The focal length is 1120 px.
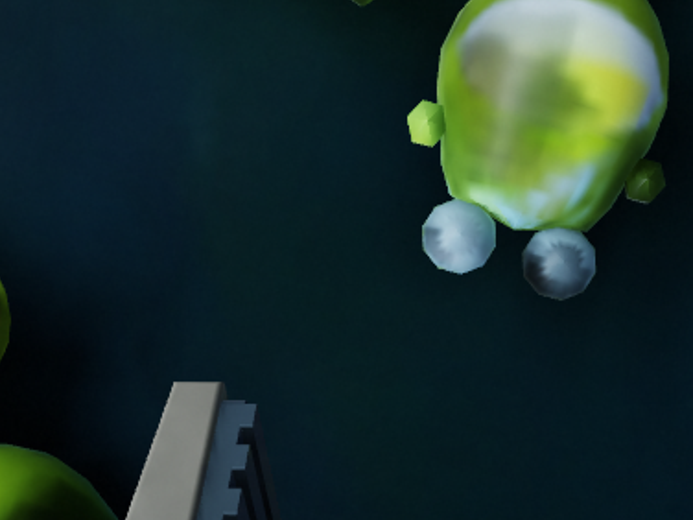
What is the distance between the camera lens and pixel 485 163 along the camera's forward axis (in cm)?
15.1

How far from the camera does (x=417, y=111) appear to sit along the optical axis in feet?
0.51

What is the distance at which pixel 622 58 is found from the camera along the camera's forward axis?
144 millimetres

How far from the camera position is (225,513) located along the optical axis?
0.09m

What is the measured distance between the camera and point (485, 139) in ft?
0.49

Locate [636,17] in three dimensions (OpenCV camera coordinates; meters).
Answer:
(0.039, -0.033, 0.147)

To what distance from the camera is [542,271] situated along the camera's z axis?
0.15 meters

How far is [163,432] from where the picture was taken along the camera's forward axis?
9.5 centimetres

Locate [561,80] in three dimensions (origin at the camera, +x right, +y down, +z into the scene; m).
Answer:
(0.028, -0.023, 0.142)

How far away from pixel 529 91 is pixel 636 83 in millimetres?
15

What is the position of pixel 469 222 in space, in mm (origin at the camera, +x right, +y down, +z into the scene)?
(17, -5, 154)

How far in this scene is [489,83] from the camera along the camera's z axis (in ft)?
0.48

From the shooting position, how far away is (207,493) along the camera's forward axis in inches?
3.59
